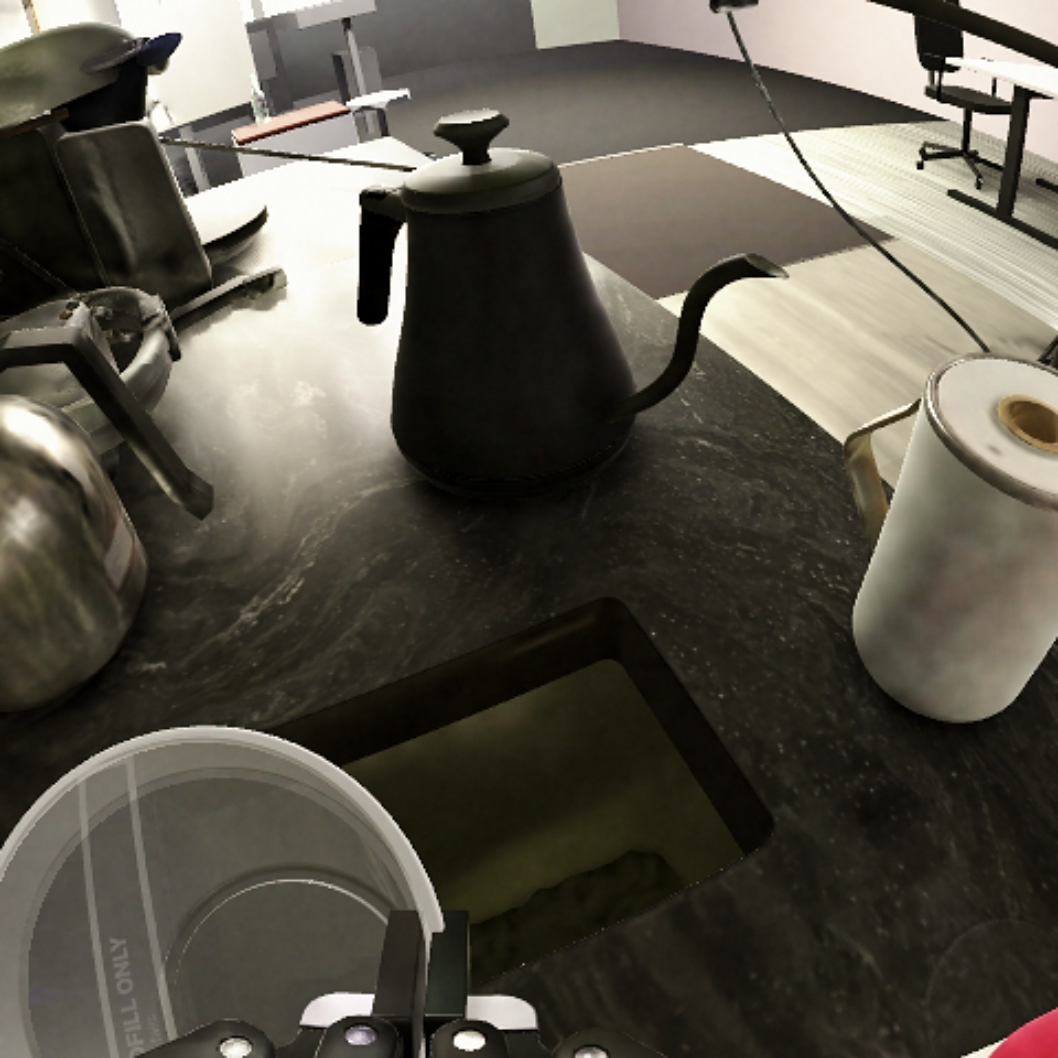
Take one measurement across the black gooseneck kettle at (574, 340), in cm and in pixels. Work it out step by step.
True size ≈ 14.6 cm
Opposite edges: (569, 209), (581, 482)
Apparent size = √((581 - 569)² + (482 - 209)²) = 273 px
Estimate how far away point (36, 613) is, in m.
0.304
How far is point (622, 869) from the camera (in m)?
0.821
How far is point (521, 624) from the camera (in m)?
0.340
